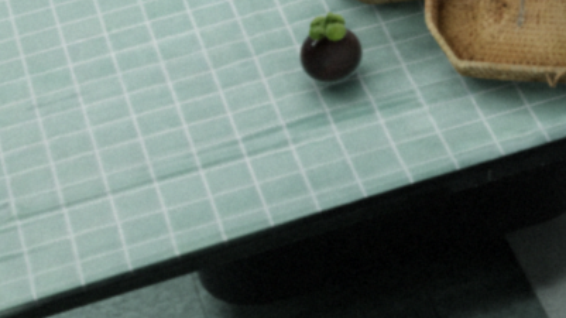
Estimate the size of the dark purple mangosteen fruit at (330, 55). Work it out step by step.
Physical size ≈ 6.7 cm
Edges: (309, 25), (347, 77)
Apparent size = √((347 - 309)² + (77 - 25)²) = 64 px
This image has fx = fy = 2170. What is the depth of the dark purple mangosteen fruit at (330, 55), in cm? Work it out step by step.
Depth = focal length × physical size / apparent size = 2170 × 6.7 / 64 = 227.2 cm
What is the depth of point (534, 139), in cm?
210.6
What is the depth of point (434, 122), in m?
2.154
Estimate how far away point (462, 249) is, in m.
3.100
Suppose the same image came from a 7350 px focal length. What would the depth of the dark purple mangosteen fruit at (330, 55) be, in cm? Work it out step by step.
Depth = focal length × physical size / apparent size = 7350 × 6.7 / 64 = 769.5 cm
